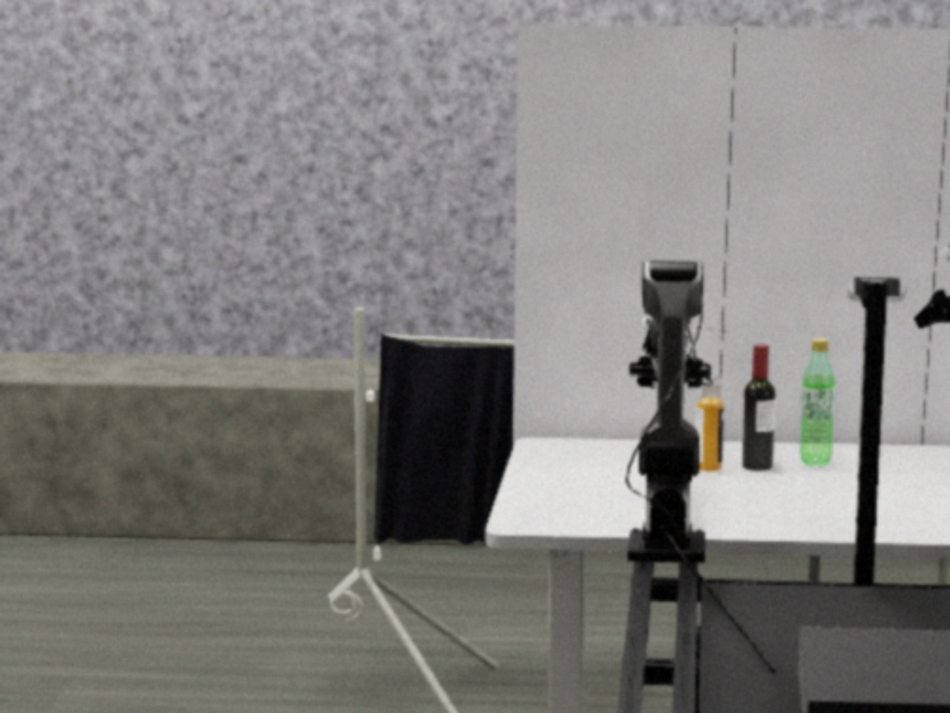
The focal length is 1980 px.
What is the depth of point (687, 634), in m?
2.878
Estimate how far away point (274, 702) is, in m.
4.517
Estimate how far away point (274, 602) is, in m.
5.136
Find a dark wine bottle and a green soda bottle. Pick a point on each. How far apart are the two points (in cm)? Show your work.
Dark wine bottle: pixel (756, 453), depth ≈ 368.8 cm
Green soda bottle: pixel (813, 451), depth ≈ 370.7 cm
Offset in the image plane ≈ 10.7 cm
Depth offset = 370.7 − 368.8 = 1.9 cm
Distance = √(offset in the image plane² + depth offset²) = √(10.7² + 1.9²) = 10.9 cm
